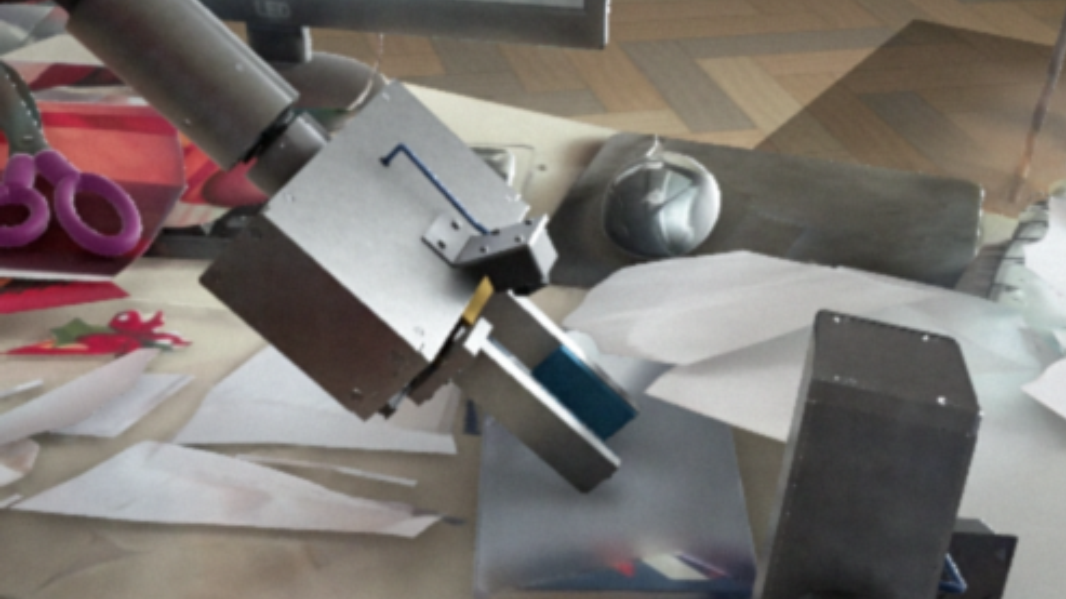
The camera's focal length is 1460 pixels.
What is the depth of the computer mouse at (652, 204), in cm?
85.1
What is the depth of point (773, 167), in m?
0.951
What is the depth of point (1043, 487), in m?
0.543
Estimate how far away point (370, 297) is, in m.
0.545
